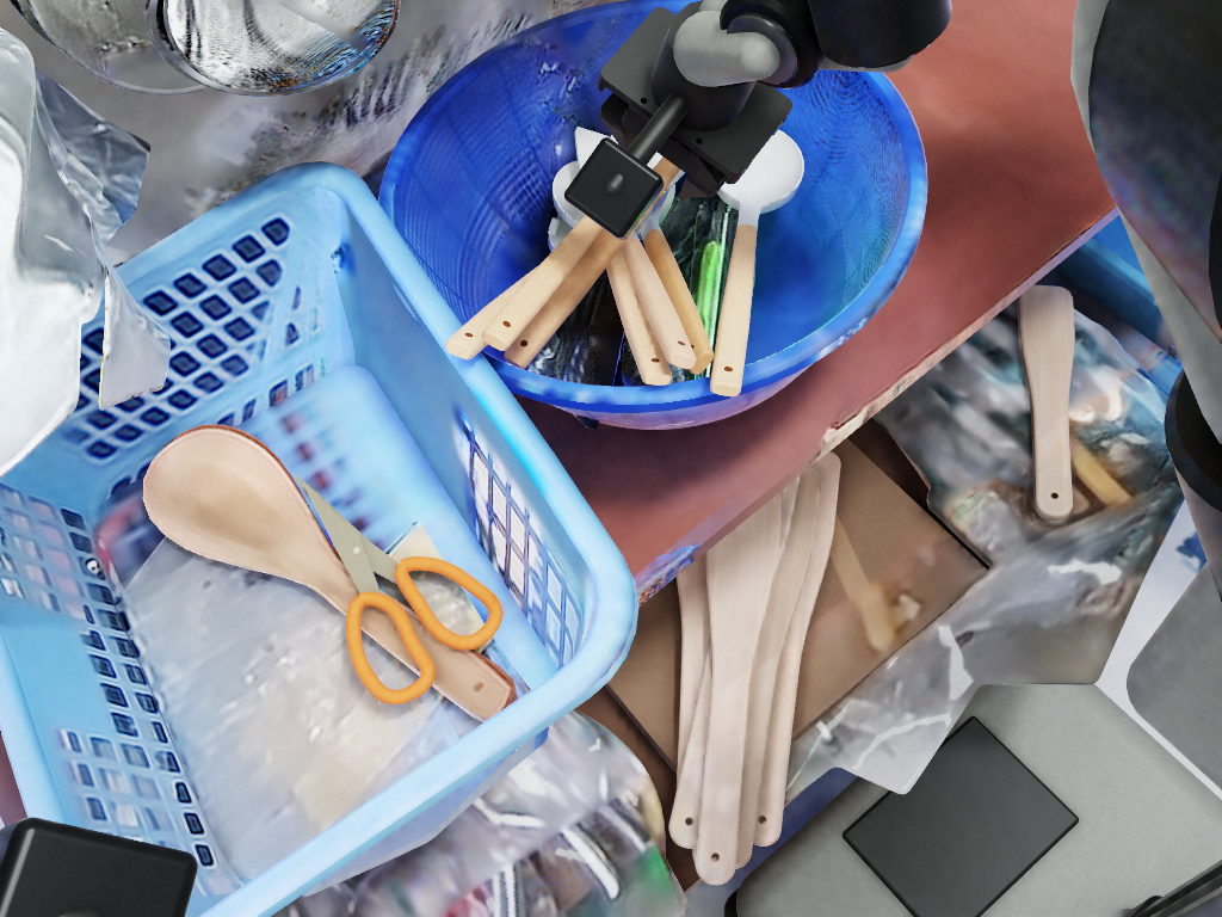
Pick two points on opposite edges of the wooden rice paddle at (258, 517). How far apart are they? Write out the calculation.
Real size ≈ 7.8 cm
Opposite edges: (238, 566), (282, 463)
Apparent size = sqrt((282 - 238)^2 + (566 - 463)^2) = 112 px
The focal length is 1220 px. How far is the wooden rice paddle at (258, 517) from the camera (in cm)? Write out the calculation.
Distance = focal length * real size / apparent size = 1220 * 7.8 / 112 = 85.0 cm
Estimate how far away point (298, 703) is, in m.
0.749
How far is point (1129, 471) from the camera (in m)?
1.181
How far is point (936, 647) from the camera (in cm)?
115.4
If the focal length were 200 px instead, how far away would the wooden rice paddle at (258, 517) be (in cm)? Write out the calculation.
Distance = focal length * real size / apparent size = 200 * 7.8 / 112 = 13.9 cm
